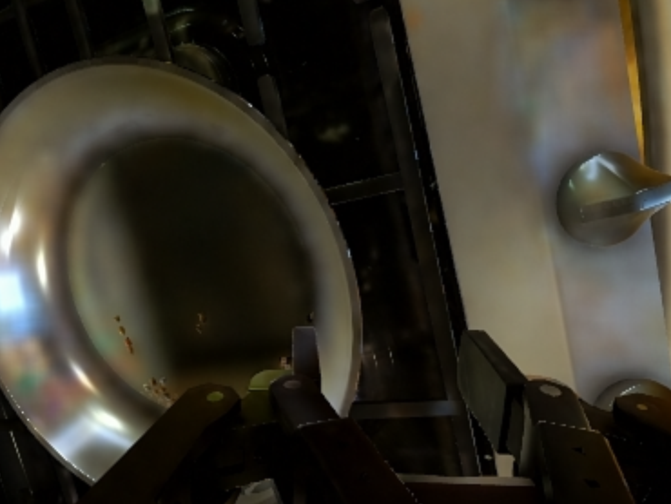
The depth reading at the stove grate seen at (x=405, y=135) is 9.7 inches.
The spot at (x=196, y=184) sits 11.1 inches from the camera.
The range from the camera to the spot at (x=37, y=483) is 18.0 inches.
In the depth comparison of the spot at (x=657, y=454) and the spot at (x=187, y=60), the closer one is the spot at (x=657, y=454).
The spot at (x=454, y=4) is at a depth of 9.4 inches.
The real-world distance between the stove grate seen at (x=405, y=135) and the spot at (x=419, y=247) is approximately 2.3 inches.
